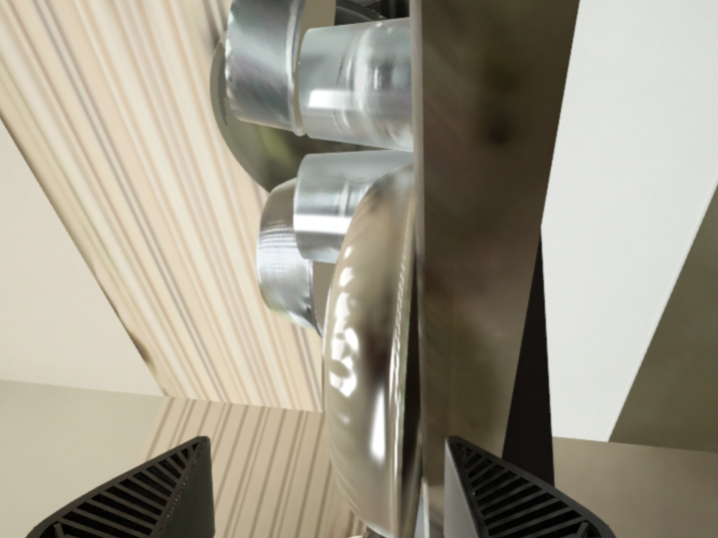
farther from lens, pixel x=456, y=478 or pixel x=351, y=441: pixel x=351, y=441
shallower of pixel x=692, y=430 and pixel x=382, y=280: pixel x=382, y=280
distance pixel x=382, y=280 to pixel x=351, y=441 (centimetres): 5.4
